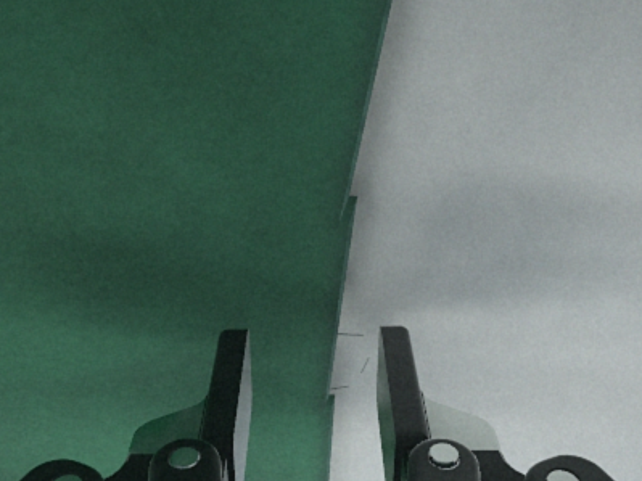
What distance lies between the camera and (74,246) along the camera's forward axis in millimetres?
161

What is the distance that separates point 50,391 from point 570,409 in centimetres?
14.5

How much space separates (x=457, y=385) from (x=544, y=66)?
0.109m

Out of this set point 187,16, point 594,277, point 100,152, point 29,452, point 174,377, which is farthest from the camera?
point 29,452

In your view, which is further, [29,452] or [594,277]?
[29,452]

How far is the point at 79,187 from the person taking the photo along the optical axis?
14.7 centimetres

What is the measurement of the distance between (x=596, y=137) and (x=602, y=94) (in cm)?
1.1

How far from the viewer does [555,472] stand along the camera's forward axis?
0.423 ft

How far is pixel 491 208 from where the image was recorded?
162 millimetres

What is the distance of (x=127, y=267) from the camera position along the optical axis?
6.55 inches

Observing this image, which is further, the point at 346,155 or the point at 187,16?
the point at 346,155

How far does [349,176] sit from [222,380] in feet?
0.155

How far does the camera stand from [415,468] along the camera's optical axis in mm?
131

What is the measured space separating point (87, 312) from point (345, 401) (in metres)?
0.080

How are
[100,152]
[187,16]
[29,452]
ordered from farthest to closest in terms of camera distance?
1. [29,452]
2. [100,152]
3. [187,16]

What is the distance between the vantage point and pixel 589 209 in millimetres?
163

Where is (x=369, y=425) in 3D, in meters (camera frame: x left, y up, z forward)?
(-0.014, -0.055, 0.236)

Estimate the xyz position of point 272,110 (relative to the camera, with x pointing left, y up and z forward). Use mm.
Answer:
(8, 22, 134)

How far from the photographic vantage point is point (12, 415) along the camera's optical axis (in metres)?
0.216

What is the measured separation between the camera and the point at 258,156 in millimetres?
142

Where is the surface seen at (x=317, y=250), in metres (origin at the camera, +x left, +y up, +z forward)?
(0.001, -0.002, 0.163)

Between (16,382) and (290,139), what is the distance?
11.0 cm
